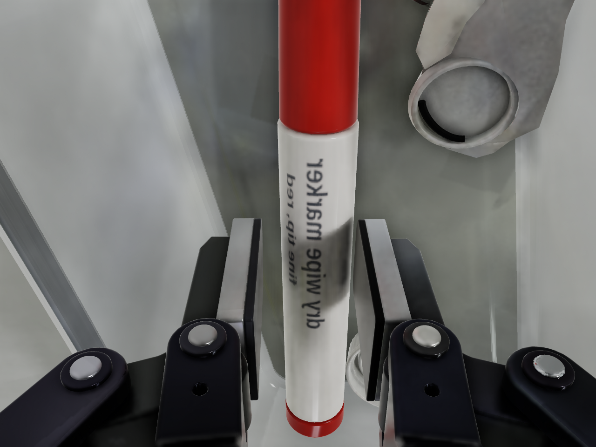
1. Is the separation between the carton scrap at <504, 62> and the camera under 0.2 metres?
Yes.
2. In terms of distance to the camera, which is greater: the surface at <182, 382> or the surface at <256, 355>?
surface at <256, 355>
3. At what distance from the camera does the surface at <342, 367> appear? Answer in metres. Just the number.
0.157
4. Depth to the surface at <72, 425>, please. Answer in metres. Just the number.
0.079
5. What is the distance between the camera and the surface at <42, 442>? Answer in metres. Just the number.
0.076
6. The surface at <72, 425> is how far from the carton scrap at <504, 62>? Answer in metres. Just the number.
0.095
